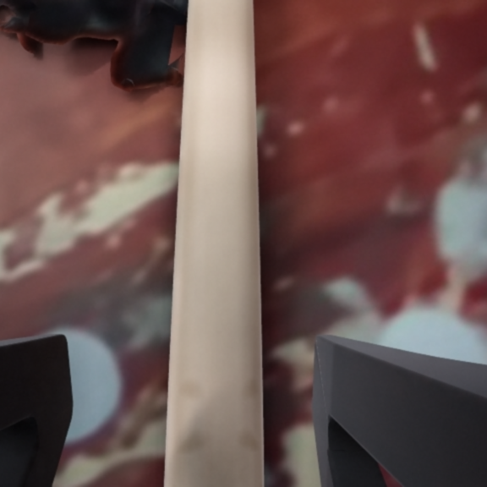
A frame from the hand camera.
Prompt: lateral/vertical alignment correction for the spot at pixel <180, 230>
Report lengths in mm.
Response: 6 mm left, then 14 mm up

Prompt: How far must you still advance to be level with the spot at pixel <192, 426>, in mm?
Response: 16 mm

Prompt: Is 50 mm more than the distance from the fingertips to the spot at pixel <199, 316>?
[A] Yes [B] No
Response: [A]

Prompt: Forward distance along the gripper's axis, fingertips to the spot at pixel <180, 230>?
[A] 70 mm [B] 20 mm [C] 11 mm [D] 37 mm
Response: [D]

